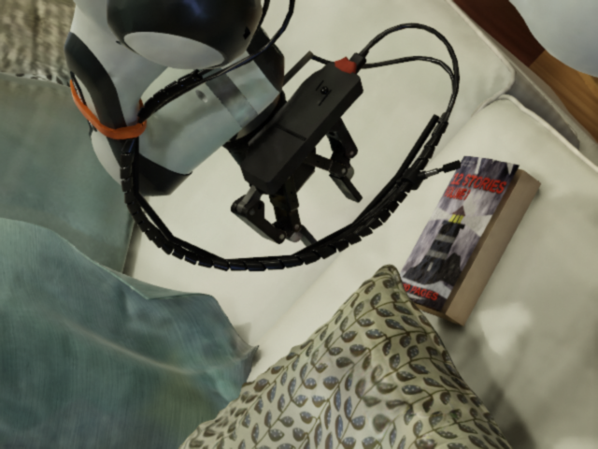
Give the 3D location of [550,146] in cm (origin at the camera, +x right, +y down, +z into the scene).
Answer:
(26.9, -8.3, 208.7)

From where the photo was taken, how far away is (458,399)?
70.70 inches

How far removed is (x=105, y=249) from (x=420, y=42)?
480 mm

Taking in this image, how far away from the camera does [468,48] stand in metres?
2.279

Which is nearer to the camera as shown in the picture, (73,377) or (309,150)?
(309,150)

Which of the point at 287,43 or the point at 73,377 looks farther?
the point at 287,43

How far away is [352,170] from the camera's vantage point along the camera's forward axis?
1938 millimetres

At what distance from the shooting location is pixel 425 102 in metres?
2.251

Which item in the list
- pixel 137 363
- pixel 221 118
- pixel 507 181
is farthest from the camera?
pixel 137 363

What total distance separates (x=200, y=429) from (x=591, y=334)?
0.404 metres

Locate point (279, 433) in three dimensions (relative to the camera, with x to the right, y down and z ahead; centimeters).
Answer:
(-1.9, 20.2, 188.9)

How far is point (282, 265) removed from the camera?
1727 millimetres

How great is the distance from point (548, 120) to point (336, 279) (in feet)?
1.004

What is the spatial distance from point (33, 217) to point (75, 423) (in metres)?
0.449

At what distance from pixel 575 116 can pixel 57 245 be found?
34.97 inches

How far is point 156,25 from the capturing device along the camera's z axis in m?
1.274

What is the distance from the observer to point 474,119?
2.190 metres

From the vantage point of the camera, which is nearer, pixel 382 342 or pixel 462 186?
pixel 382 342

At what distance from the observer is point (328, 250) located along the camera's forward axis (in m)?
1.728

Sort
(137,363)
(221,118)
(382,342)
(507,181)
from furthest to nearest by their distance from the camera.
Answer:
1. (137,363)
2. (507,181)
3. (382,342)
4. (221,118)

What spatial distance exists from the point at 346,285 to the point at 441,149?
19.0 cm

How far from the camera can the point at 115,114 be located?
5.135 ft

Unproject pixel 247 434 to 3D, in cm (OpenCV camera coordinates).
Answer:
(-5.1, 20.6, 192.1)
